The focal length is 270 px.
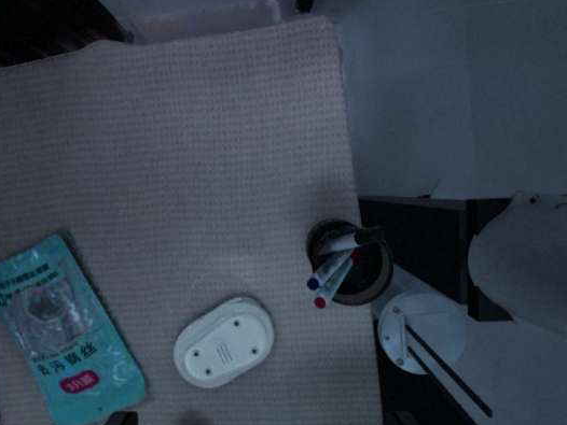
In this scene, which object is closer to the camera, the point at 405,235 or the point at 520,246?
the point at 520,246

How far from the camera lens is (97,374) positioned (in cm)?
39.3

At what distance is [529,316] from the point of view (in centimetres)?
36.0

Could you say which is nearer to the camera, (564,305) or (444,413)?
(564,305)

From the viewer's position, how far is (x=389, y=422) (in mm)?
95

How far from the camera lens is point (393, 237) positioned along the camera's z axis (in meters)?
0.64

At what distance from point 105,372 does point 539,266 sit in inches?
22.63

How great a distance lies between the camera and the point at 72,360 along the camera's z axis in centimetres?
38.1

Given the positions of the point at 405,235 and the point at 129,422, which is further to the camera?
the point at 405,235

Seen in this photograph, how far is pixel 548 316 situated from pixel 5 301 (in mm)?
702

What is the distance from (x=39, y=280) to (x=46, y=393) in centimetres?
18.8

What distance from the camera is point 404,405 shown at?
70.0cm

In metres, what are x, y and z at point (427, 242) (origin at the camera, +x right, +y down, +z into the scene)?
(0.252, 0.053, 0.498)

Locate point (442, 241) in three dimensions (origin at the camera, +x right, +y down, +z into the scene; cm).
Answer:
(25.3, 4.6, 45.4)

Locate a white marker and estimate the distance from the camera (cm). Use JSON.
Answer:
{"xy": [339, 258], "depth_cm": 32.6}

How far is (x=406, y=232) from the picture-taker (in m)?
0.57

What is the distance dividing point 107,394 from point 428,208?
59.6cm

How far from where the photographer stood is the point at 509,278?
1.137 ft

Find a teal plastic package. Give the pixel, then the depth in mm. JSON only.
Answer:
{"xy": [77, 333], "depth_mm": 378}
